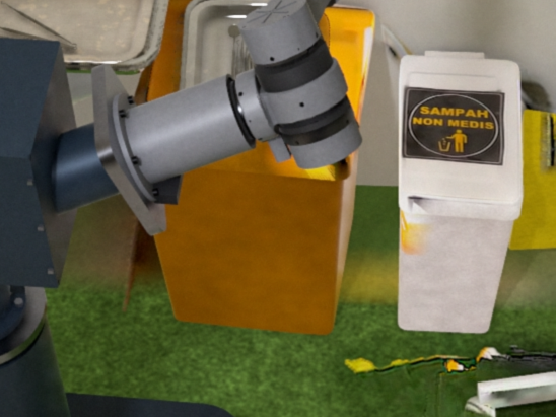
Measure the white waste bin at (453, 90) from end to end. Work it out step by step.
Actual size ≈ 47.6 cm
Endpoints: (459, 331), (461, 51)
Size in the image = √((461 − 459)² + (331 − 51)²) = 280 px
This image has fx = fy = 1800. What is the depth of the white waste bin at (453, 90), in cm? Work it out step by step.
Depth = focal length × actual size ÷ size in the image = 1800 × 47.6 ÷ 280 = 306.0 cm
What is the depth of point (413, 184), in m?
2.769
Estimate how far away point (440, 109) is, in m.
2.872
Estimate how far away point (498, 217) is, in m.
2.777
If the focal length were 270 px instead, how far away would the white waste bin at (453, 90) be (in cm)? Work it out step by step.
Depth = focal length × actual size ÷ size in the image = 270 × 47.6 ÷ 280 = 45.9 cm
